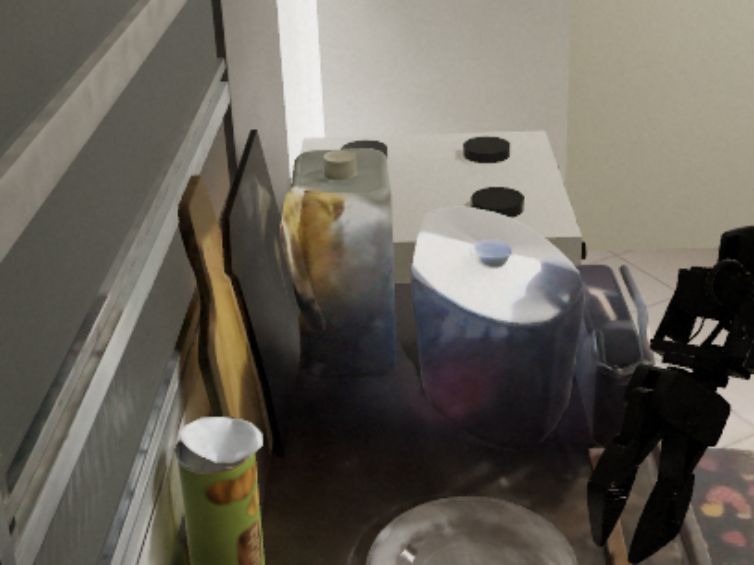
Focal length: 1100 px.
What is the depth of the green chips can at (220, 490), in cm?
105.7
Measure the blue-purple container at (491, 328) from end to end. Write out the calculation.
Physical size: about 30.3 cm
Endpoints: (474, 436), (508, 217)
Apparent size = sqrt((508 - 474)^2 + (436 - 217)^2) = 222 px
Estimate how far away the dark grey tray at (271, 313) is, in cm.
143.7
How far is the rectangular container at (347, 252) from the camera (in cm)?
156.5
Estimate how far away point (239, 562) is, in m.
1.09
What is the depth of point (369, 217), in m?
1.45
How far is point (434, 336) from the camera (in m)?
1.40
